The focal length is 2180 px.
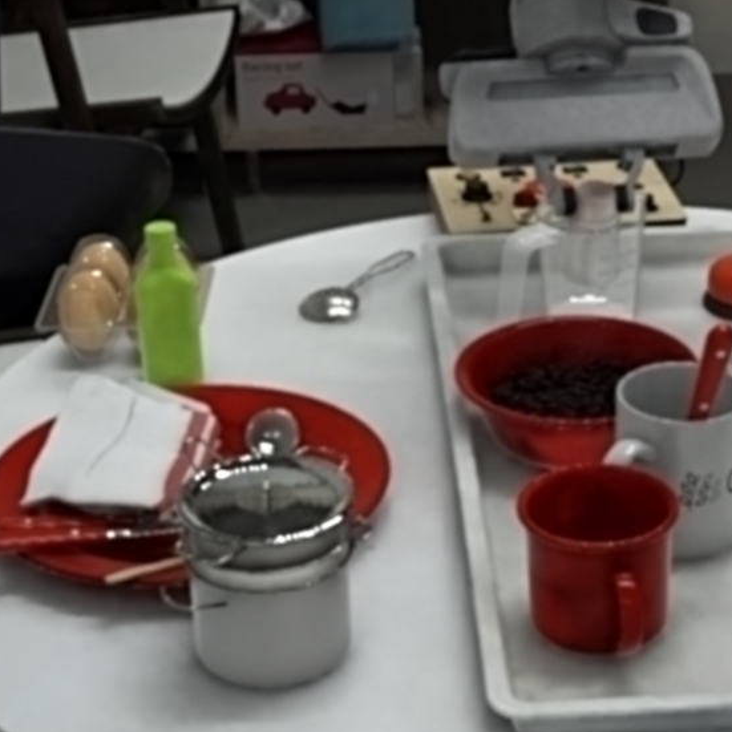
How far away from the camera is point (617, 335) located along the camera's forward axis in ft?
4.92

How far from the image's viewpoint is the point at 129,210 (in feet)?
8.61

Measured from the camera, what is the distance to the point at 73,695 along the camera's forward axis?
1.23m

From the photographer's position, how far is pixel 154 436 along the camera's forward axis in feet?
4.71

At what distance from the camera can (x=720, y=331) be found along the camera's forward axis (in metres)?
1.22

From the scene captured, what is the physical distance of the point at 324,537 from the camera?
1.20 meters

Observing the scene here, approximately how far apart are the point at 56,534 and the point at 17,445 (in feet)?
0.44

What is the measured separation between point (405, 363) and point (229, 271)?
0.22 meters

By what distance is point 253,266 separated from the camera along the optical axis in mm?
1759

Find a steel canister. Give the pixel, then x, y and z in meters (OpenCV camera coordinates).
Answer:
(280, 637), at (-0.046, 0.149, 1.212)

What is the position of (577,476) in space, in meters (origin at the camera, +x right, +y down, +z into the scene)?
(0.123, 0.064, 1.265)

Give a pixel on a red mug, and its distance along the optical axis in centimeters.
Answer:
(626,554), 119.7 centimeters

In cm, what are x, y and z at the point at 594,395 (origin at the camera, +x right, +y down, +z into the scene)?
(15.3, 2.0, 145.4)

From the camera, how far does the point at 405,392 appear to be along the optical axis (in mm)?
1550
